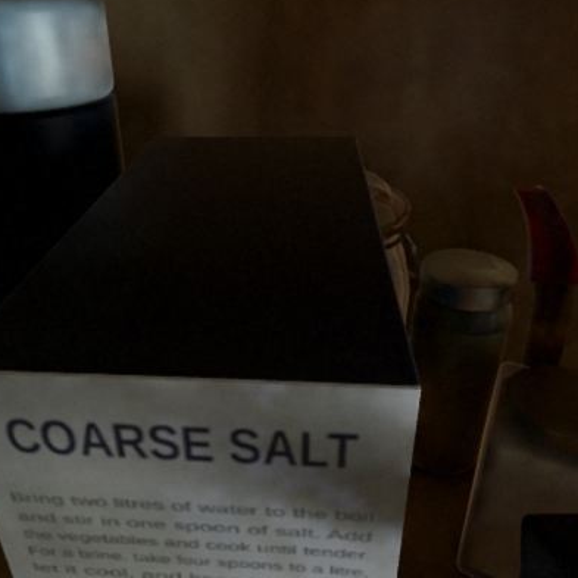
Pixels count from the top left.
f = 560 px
What's the horizontal offset of pixel (x=68, y=66) from the tool tip in this view (millimetres)? Format: JSON Positive means right.
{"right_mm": -53}

How far away from the viewer does pixel (x=68, y=66) sit (millimetres)? Format: JSON
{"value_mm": 179}

